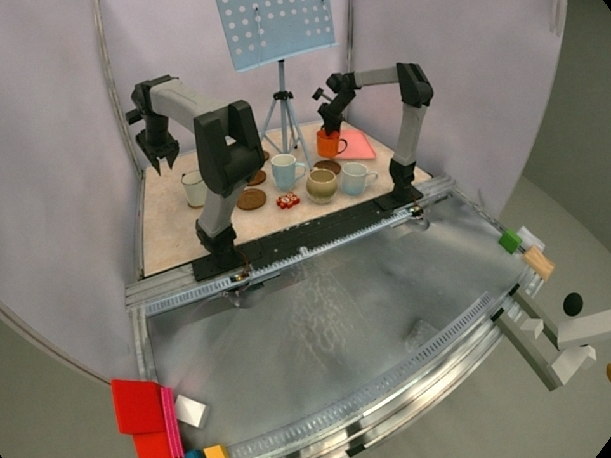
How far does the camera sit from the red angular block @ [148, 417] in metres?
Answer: The estimated depth of the red angular block @ [148, 417] from the camera is 0.318 m.
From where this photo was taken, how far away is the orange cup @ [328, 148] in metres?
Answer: The z-distance from the camera to the orange cup @ [328, 148] is 0.931 m.
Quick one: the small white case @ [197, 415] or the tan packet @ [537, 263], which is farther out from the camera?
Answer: Ranking the tan packet @ [537, 263] and the small white case @ [197, 415] by depth, the farther comes out as the tan packet.
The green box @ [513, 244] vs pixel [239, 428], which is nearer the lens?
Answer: From the camera's viewpoint, the closer of the green box @ [513, 244] and pixel [239, 428] is pixel [239, 428].
